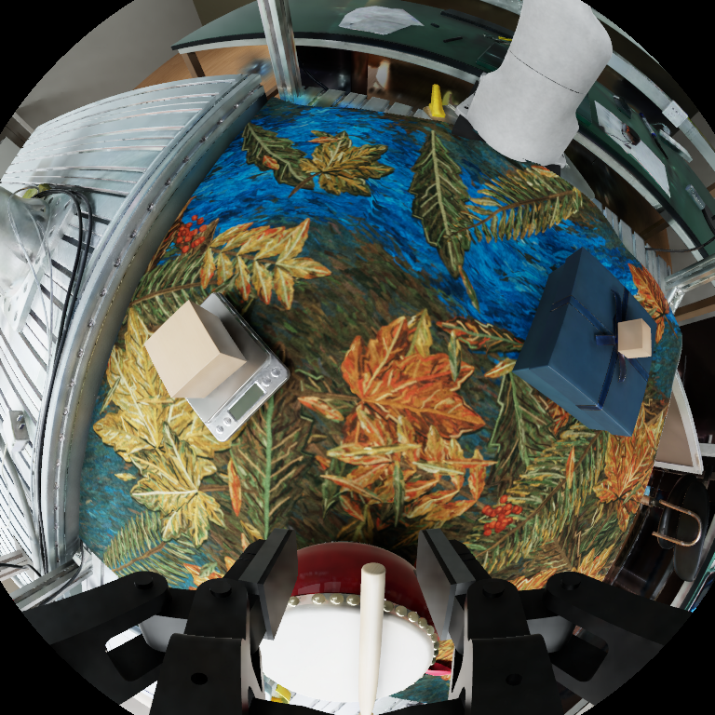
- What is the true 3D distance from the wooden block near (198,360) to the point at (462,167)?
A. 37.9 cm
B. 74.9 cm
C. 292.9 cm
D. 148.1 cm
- A.
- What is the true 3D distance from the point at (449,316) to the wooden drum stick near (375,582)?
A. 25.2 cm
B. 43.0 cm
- A.
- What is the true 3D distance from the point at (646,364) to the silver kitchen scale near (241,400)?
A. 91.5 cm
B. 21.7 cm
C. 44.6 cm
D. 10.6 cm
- C.
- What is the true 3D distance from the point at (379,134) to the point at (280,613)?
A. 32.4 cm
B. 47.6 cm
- B.
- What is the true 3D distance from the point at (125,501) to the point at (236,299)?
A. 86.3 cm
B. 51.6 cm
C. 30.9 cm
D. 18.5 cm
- C.
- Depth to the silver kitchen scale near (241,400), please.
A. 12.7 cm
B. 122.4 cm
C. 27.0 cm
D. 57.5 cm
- C.
